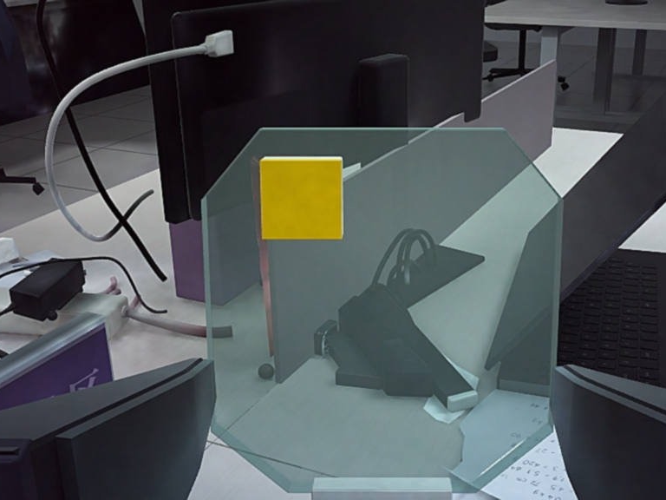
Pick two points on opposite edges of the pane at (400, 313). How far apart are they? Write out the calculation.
Real span ≈ 7.2 cm
Edge pixels: (205, 313), (558, 313)
Span in the image = 558 - 205 = 353 px
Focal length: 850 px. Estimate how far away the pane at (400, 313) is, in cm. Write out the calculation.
Depth = focal length · real span / span in the image = 850 · 7.2 / 353 = 17.3 cm
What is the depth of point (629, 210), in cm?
73.3
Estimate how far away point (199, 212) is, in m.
0.789
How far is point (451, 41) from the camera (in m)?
1.070
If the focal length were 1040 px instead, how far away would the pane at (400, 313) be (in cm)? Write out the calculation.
Depth = focal length · real span / span in the image = 1040 · 7.2 / 353 = 21.2 cm
